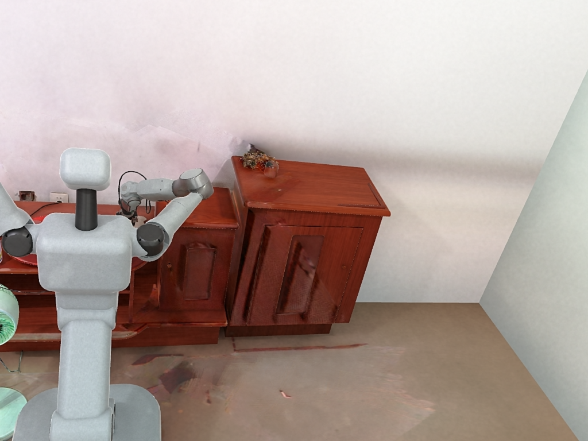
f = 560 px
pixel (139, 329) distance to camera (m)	2.8
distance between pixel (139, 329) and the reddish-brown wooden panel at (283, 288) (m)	0.8
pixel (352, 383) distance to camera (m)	3.1
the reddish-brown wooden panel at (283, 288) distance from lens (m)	2.9
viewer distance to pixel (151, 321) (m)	2.8
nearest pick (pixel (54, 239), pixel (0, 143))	pixel (54, 239)
